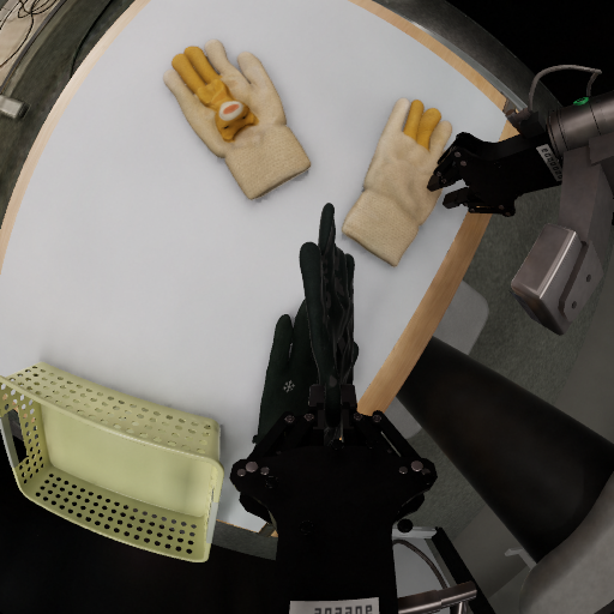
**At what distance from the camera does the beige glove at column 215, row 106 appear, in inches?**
9.5 in

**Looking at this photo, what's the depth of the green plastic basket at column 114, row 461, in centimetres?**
31.6 cm

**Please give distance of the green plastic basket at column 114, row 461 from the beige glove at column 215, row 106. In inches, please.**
17.6 in

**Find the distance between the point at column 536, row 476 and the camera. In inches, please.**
6.9 in

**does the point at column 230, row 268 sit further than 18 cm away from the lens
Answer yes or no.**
yes

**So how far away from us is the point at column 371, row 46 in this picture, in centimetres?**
26.3 cm

